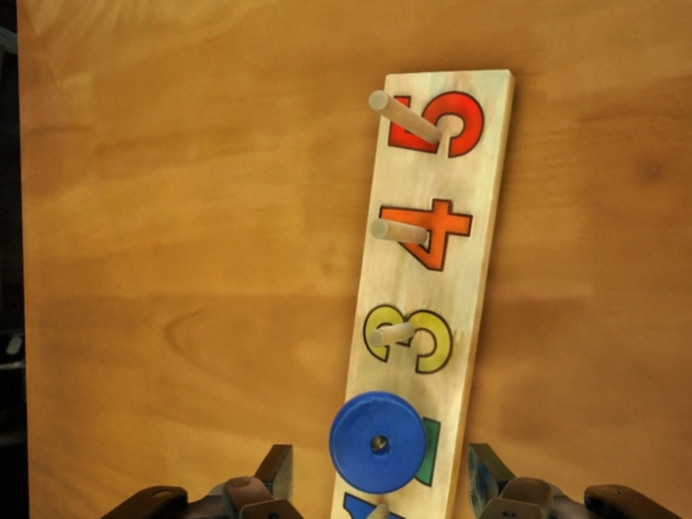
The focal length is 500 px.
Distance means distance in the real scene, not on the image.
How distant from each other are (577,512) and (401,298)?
10.4cm

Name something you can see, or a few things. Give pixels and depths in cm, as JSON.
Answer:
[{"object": "blue round block", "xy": [375, 413], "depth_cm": 19.1}]

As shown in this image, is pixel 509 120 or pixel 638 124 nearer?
pixel 638 124

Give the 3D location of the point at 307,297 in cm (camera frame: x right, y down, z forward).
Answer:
(-1.9, 1.9, 24.9)

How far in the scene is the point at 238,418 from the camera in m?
0.274

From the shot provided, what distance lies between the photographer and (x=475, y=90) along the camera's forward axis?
193 millimetres

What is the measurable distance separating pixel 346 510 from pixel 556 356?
117 mm

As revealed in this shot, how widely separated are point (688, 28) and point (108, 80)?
1.052 ft

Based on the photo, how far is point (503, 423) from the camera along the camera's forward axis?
0.655ft

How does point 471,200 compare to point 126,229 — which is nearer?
point 471,200

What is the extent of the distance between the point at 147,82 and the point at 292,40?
0.111 m

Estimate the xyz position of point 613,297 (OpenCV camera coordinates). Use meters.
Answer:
(0.098, 0.014, 0.178)

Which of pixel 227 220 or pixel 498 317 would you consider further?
pixel 227 220

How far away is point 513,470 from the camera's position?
0.198 m

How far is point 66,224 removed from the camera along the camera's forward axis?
0.356m

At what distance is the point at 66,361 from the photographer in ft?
1.174

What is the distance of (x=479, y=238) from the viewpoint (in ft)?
0.632

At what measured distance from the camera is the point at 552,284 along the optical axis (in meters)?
0.189
